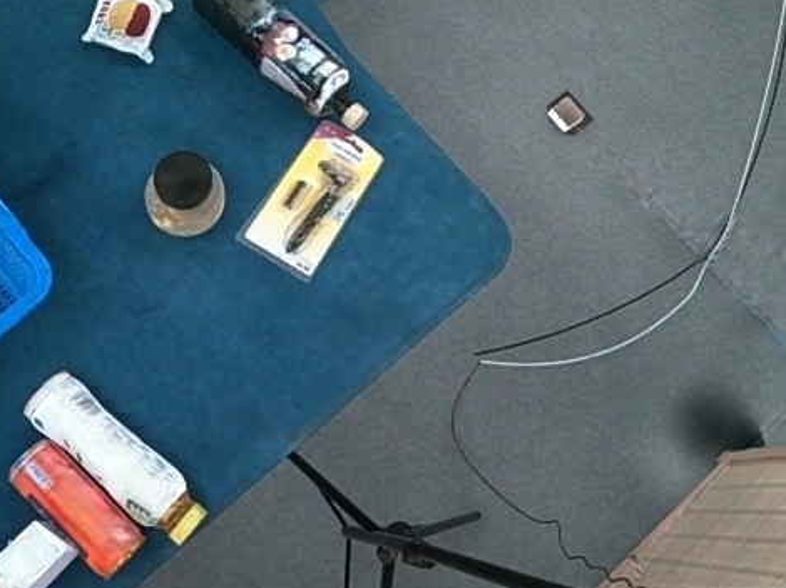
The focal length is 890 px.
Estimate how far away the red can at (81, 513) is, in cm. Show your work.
Physical size ≈ 14.9 cm
Edge pixels: (25, 454), (126, 560)
Size in the image = √((126 − 25)² + (560 − 454)²) = 146 px
Depth = focal length × physical size / size in the image = 890 × 14.9 / 146 = 90.8 cm
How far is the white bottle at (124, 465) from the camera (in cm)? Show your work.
Physical size ≈ 20.0 cm
Edge pixels: (40, 387), (182, 519)
Size in the image = √((182 − 40)² + (519 − 387)²) = 194 px
Depth = focal length × physical size / size in the image = 890 × 20.0 / 194 = 91.8 cm
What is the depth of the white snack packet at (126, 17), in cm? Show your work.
Physical size ≈ 7.7 cm
Edge pixels: (97, 6), (155, 28)
Size in the image = √((155 − 97)² + (28 − 6)²) = 62 px
Depth = focal length × physical size / size in the image = 890 × 7.7 / 62 = 110.5 cm
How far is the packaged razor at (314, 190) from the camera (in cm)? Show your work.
Physical size ≈ 19.9 cm
Edge pixels: (271, 261), (351, 132)
Size in the image = √((351 − 271)² + (261 − 132)²) = 152 px
Depth = focal length × physical size / size in the image = 890 × 19.9 / 152 = 116.5 cm
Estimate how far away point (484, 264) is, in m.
1.110
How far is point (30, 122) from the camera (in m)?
1.092
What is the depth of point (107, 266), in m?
1.043
